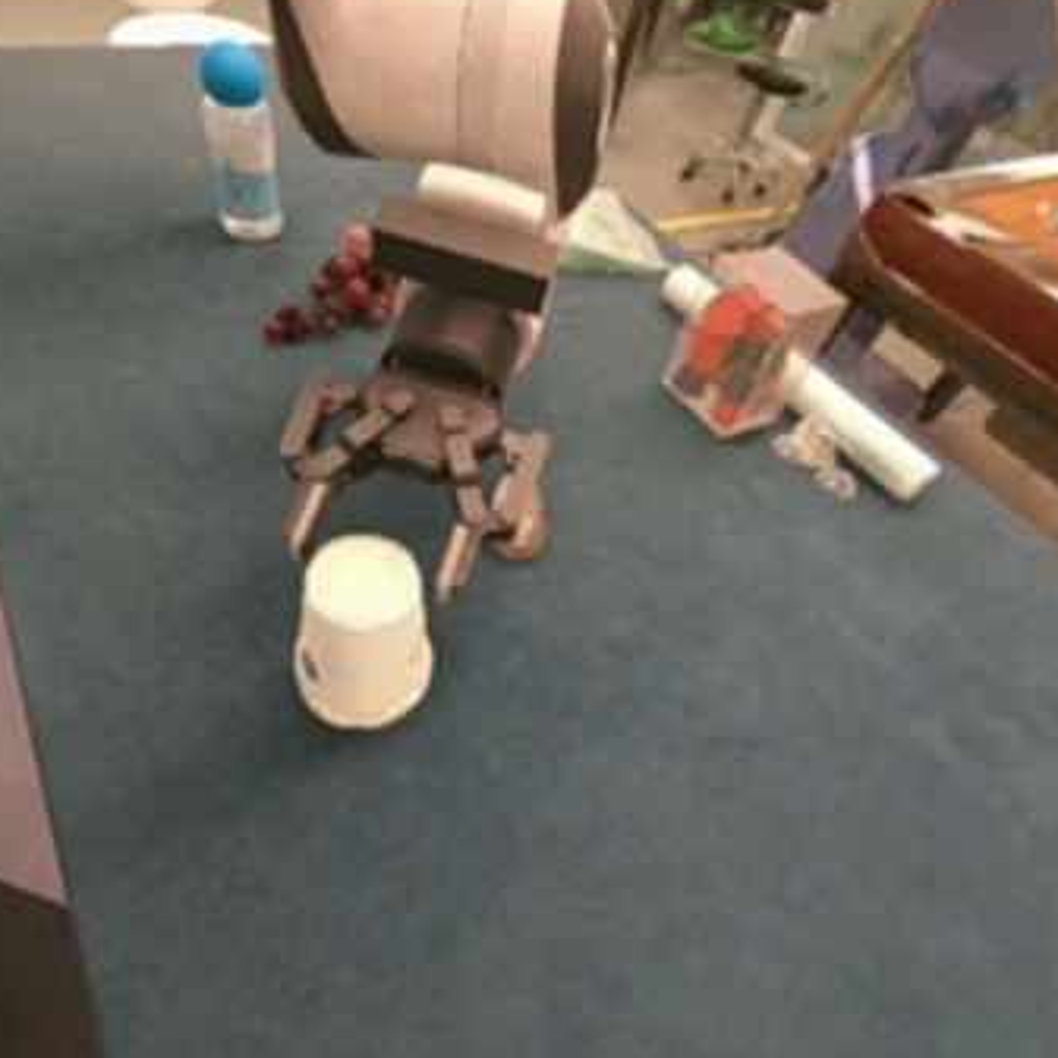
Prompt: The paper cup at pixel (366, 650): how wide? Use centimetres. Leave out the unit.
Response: 5.8

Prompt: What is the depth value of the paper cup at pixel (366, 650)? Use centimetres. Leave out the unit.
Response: 30.0

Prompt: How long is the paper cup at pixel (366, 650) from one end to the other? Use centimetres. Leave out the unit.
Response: 10.1

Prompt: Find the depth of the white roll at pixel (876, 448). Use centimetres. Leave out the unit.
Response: 52.7

